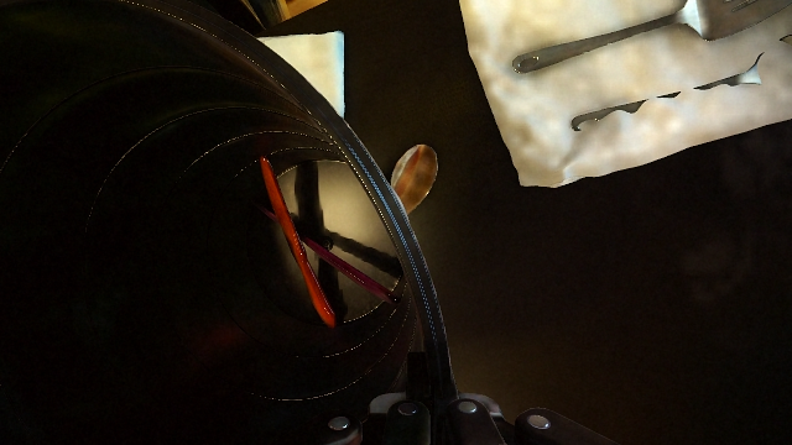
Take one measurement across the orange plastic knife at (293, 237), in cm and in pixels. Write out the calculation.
Real span ≈ 17.3 cm
Edge pixels: (259, 159), (332, 328)
Apparent span = √((332 - 259)² + (328 - 159)²) = 184 px
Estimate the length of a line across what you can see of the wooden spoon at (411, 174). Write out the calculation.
Real span ≈ 4.8 cm
Edge pixels: (397, 162), (430, 190)
Apparent span = √((430 - 397)² + (190 - 162)²) = 43 px
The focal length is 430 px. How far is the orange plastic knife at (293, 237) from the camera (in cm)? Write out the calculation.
Depth = focal length × real span / apparent span = 430 × 17.3 / 184 = 40.4 cm
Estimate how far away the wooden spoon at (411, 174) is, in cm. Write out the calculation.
Depth = focal length × real span / apparent span = 430 × 4.8 / 43 = 48.0 cm
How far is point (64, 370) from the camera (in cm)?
26.8
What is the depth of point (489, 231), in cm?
48.4
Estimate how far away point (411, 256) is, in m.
0.133
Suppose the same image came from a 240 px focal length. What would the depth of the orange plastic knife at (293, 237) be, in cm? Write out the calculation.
Depth = focal length × real span / apparent span = 240 × 17.3 / 184 = 22.6 cm
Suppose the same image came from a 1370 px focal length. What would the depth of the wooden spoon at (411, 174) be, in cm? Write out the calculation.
Depth = focal length × real span / apparent span = 1370 × 4.8 / 43 = 152.9 cm
